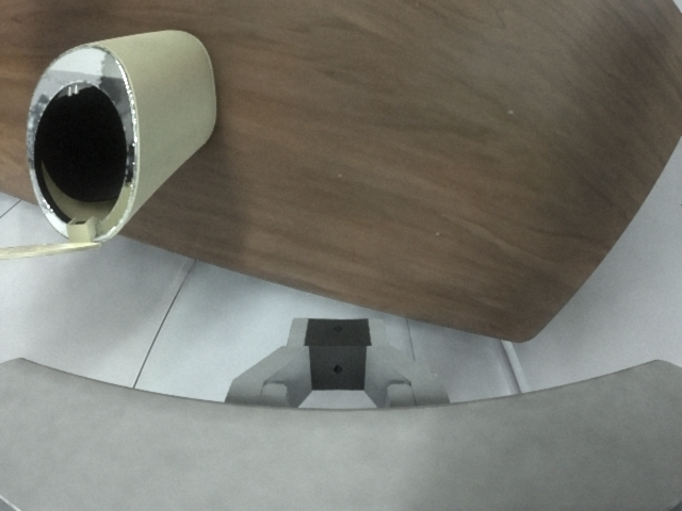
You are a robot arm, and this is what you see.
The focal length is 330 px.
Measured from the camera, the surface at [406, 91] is 27.8 cm away.
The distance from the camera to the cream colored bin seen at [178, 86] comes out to 20.7 cm.
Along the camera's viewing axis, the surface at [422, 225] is 36.7 cm out.
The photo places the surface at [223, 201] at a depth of 34.9 cm.
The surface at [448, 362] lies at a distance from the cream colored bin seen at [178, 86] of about 55.1 cm.
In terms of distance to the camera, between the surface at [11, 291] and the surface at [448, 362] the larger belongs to the surface at [448, 362].
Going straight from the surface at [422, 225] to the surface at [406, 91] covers 15.4 cm.
